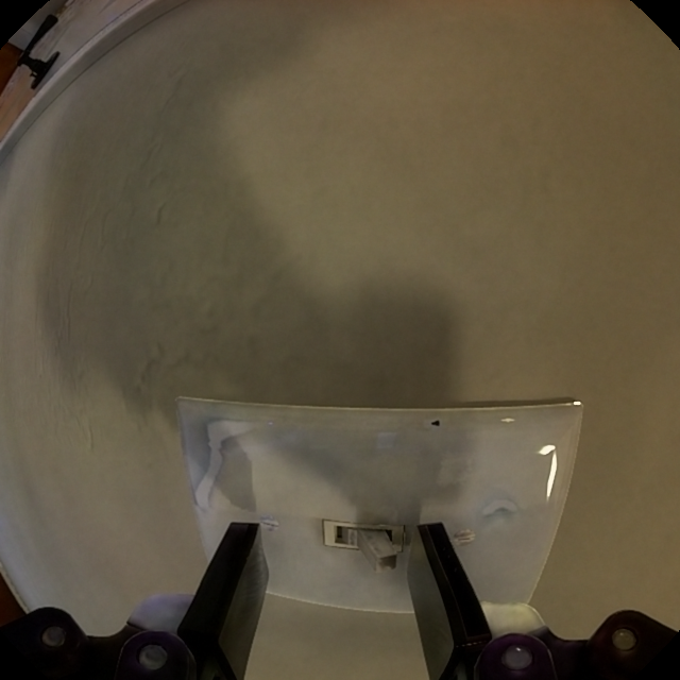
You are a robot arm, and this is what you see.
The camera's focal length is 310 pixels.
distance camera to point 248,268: 9.0 centimeters
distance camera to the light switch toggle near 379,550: 6.8 centimeters
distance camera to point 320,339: 8.6 centimeters
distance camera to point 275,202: 8.8 centimeters
